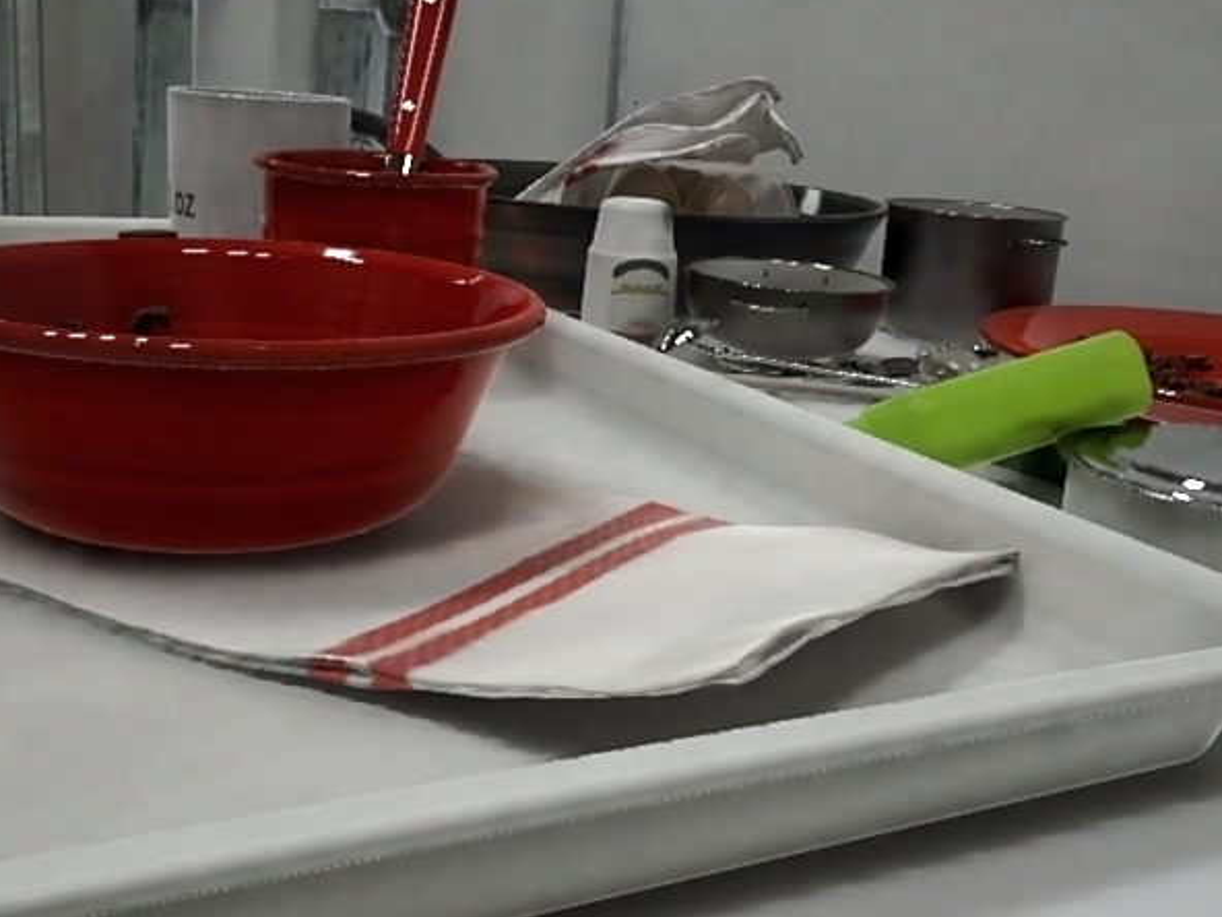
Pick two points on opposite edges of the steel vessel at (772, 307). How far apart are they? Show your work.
Real size ≈ 8.6 cm
Opposite edges: (685, 293), (879, 325)
Size in the image = √((879 - 685)² + (325 - 293)²) = 197 px
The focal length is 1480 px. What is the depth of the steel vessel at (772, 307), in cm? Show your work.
Depth = focal length × real size / size in the image = 1480 × 8.6 / 197 = 64.6 cm
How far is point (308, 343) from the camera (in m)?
0.305
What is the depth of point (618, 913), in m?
0.230
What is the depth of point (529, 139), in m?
1.426
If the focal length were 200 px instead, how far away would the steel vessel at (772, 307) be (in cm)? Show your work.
Depth = focal length × real size / size in the image = 200 × 8.6 / 197 = 8.7 cm
